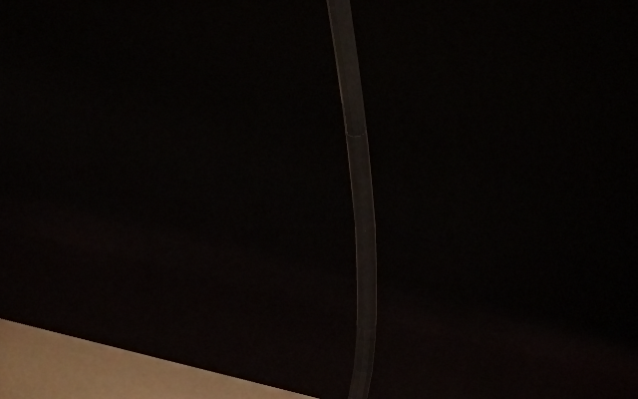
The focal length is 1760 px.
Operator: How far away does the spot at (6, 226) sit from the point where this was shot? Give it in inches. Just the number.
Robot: 25.9
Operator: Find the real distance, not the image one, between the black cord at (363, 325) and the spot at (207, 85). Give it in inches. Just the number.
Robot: 3.7
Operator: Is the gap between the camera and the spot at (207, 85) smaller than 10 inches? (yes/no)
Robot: No.
